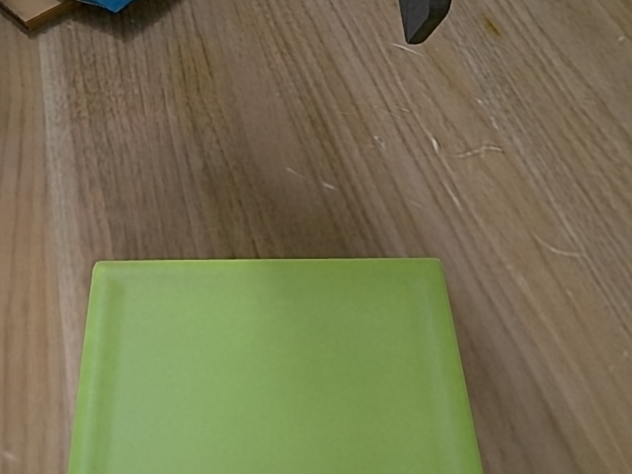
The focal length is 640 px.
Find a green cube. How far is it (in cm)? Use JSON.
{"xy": [203, 427], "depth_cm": 8.5}
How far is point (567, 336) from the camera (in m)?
0.236
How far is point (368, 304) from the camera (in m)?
0.094
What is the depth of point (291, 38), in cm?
32.1
